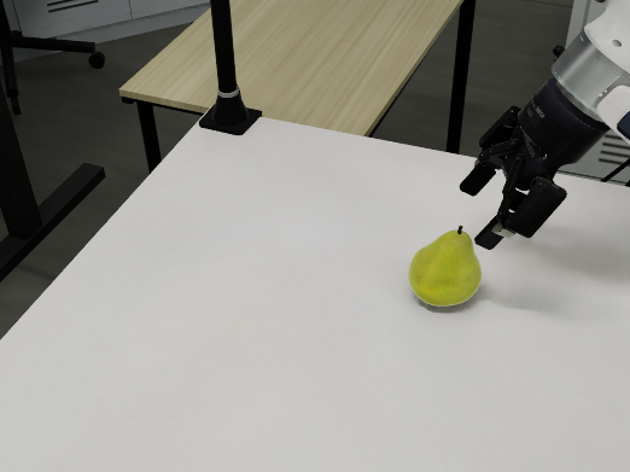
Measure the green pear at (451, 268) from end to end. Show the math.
Actual size ≈ 7.8 cm
Endpoints: (411, 289), (476, 256)
Size in the image = √((476 - 411)² + (289 - 256)²) = 73 px
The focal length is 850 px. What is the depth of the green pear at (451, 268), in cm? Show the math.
Distance = focal length · actual size / size in the image = 850 · 7.8 / 73 = 90.8 cm
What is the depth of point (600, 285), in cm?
96.1
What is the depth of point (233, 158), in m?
1.202
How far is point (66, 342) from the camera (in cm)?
95.5
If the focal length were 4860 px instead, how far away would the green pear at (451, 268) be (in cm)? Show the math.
Distance = focal length · actual size / size in the image = 4860 · 7.8 / 73 = 519.3 cm
